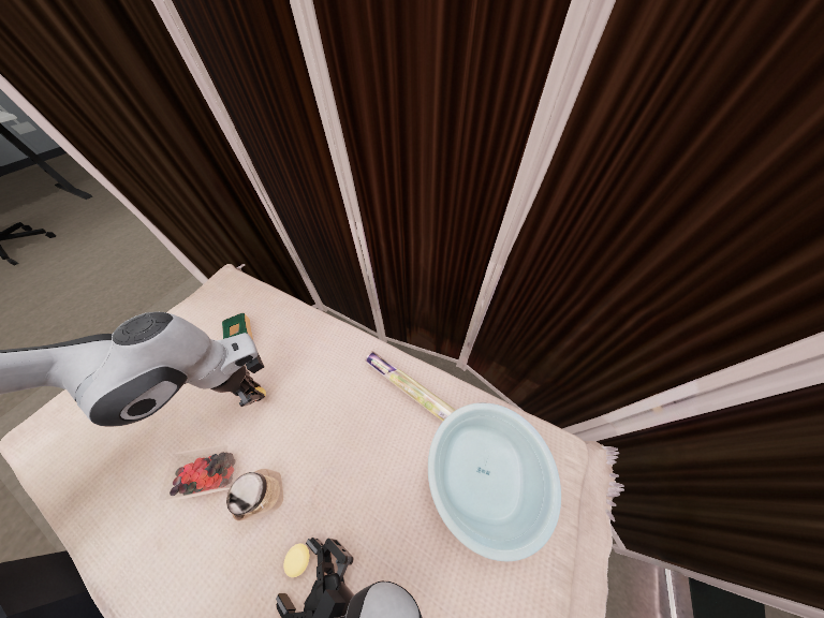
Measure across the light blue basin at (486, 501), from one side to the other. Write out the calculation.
Physical size ~ 25.2 cm
Edge pixels: (437, 510), (551, 453)
Apparent size = sqrt((551 - 437)**2 + (510 - 453)**2) = 127 px
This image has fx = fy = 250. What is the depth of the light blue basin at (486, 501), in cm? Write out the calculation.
Depth = focal length * physical size / apparent size = 250 * 25.2 / 127 = 49.6 cm
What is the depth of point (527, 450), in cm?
55.1
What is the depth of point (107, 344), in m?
0.413
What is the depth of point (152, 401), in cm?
39.5
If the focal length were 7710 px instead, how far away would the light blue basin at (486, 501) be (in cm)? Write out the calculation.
Depth = focal length * physical size / apparent size = 7710 * 25.2 / 127 = 1529.9 cm
